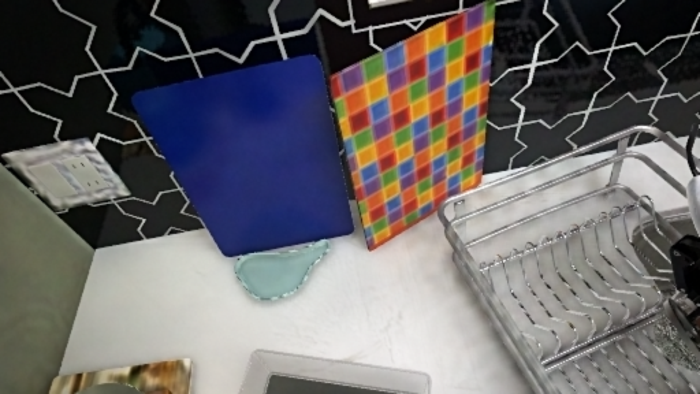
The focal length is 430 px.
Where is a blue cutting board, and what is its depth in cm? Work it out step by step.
Location: (261, 158)
Opposite edges: (175, 176), (337, 142)
Size in pixels = sqrt((337 - 175)^2 + (176 - 142)^2) = 166 px
True size: about 22.4 cm
Distance = focal length * true size / size in pixels = 430 * 22.4 / 166 = 58.0 cm
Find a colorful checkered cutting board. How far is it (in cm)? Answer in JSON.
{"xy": [399, 126], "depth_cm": 54.9}
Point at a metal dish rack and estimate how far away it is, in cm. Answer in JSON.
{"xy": [458, 241], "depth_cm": 52.2}
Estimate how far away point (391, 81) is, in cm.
49.8
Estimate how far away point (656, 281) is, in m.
0.809
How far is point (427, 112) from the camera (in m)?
0.561
